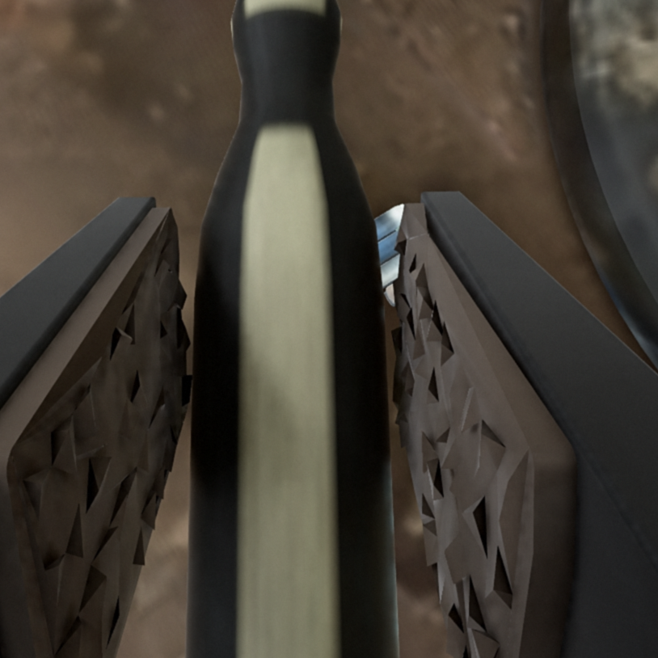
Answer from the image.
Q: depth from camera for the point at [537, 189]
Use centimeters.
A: approx. 15.4 cm
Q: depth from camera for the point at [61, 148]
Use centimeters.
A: approx. 15.2 cm
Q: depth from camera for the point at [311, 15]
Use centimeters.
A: approx. 7.6 cm
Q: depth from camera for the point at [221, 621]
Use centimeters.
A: approx. 6.4 cm
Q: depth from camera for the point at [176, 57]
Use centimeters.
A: approx. 15.4 cm
